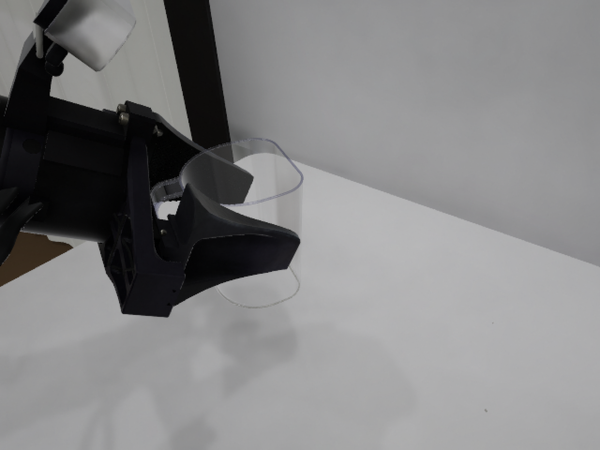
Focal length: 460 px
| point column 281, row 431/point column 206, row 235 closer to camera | Point column 206, row 235 |
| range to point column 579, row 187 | 37.3 cm |
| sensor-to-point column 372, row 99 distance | 46.0 cm |
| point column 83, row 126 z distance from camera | 19.5 cm |
